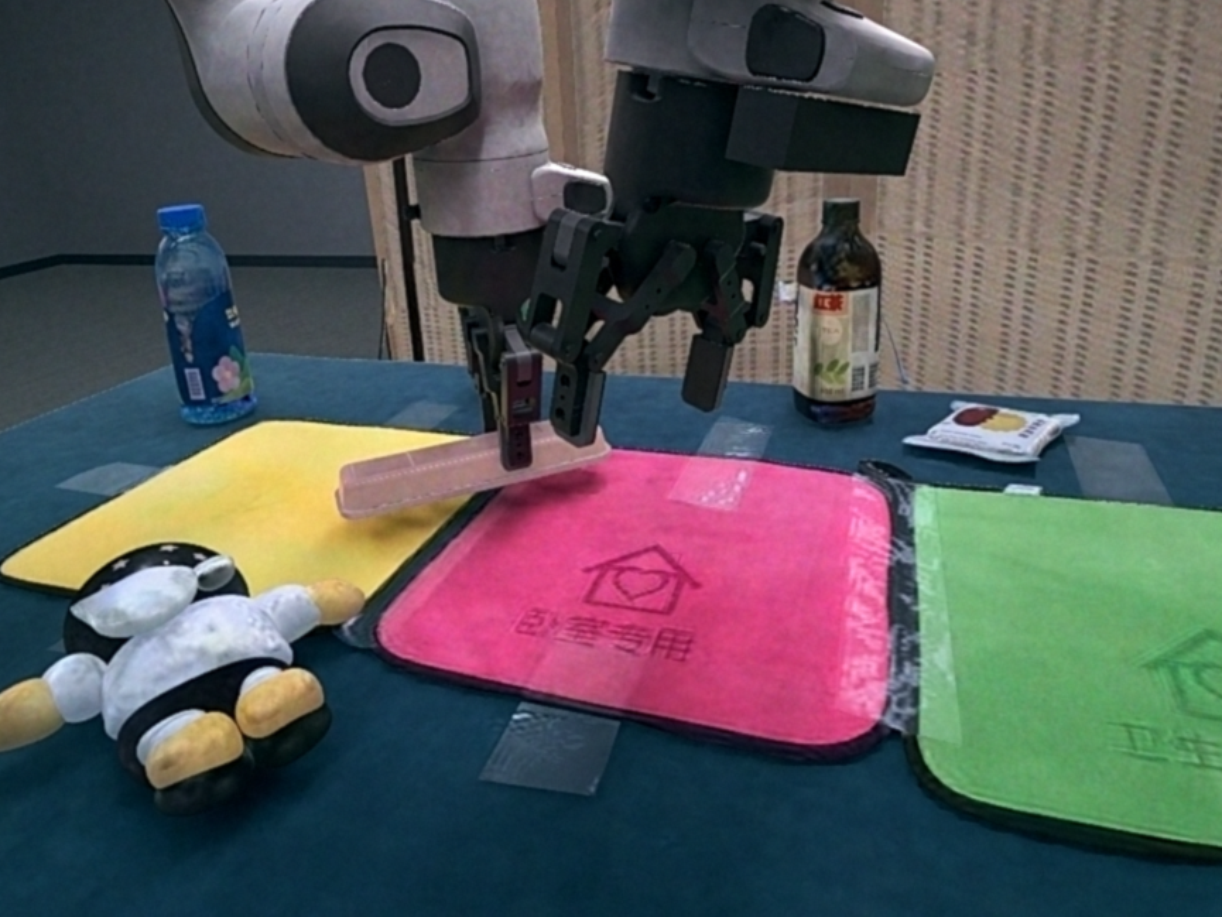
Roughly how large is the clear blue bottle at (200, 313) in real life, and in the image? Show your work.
Physical span ≈ 18.7 cm
Edges: (185, 230), (221, 421)
Span in the image = √((221 − 185)² + (421 − 230)²) = 194 px
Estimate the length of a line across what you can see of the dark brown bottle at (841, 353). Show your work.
Physical span ≈ 16.2 cm
Edges: (815, 237), (857, 420)
Span in the image = √((857 − 815)² + (420 − 237)²) = 188 px
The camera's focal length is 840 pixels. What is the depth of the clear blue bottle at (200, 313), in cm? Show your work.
Depth = focal length × physical span / span in the image = 840 × 18.7 / 194 = 81.0 cm
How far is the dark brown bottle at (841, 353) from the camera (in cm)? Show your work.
Depth = focal length × physical span / span in the image = 840 × 16.2 / 188 = 72.4 cm
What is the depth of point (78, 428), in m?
0.847
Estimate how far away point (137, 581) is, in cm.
41.3
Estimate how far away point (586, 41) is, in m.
1.351
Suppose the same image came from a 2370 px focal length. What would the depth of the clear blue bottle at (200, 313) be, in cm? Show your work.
Depth = focal length × physical span / span in the image = 2370 × 18.7 / 194 = 228.4 cm
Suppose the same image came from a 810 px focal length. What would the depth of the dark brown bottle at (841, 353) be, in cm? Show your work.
Depth = focal length × physical span / span in the image = 810 × 16.2 / 188 = 69.8 cm
